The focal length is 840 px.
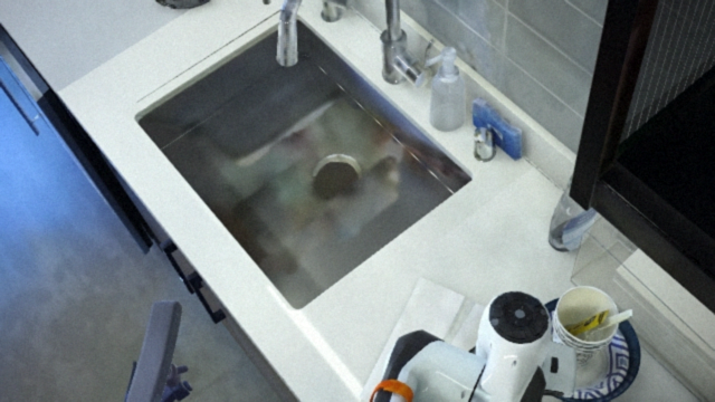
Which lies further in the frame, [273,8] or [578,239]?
[273,8]

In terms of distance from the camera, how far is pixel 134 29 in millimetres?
1798

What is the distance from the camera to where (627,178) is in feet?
2.414

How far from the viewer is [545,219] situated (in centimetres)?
146.5

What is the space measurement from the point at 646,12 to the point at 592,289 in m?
0.707

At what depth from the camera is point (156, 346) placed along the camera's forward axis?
1084mm

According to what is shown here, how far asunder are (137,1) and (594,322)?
1.210m

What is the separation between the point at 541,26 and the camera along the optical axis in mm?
1264

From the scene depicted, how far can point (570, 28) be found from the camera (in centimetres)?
120.9

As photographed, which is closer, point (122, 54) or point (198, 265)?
point (198, 265)

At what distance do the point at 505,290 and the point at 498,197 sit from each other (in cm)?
18.4

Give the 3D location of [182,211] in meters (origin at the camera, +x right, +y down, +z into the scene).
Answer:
(-0.323, 0.020, 1.548)

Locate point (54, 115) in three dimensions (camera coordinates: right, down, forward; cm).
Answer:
(-66.8, -18.8, 184.3)

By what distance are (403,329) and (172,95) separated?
0.707 meters

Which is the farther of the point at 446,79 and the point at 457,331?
the point at 446,79

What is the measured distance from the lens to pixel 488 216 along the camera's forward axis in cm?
148.0

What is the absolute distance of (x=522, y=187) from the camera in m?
1.503
